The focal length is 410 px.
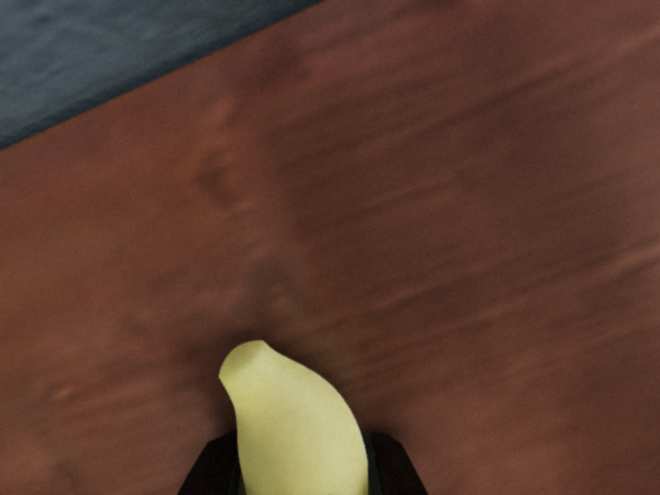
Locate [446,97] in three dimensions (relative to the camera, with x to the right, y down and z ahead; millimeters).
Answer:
(30, -38, 104)

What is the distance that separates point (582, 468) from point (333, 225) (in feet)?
0.374

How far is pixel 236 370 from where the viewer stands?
0.093m

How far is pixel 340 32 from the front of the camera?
0.328 ft

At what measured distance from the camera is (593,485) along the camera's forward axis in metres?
0.134

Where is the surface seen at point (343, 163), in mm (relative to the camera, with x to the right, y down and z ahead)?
(4, -22, 108)

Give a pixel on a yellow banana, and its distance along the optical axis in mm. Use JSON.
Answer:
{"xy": [274, 429], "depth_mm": 92}

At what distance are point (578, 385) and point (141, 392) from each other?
13.3 cm

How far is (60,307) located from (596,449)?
0.169 meters

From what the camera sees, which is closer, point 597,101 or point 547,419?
point 597,101

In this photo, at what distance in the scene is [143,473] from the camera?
0.424ft

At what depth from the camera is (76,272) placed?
11.3cm

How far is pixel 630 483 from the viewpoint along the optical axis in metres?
0.134

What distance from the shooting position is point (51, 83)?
0.091 m

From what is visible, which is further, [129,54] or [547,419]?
[547,419]

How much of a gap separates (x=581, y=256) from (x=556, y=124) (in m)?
0.038

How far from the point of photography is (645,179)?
0.361ft
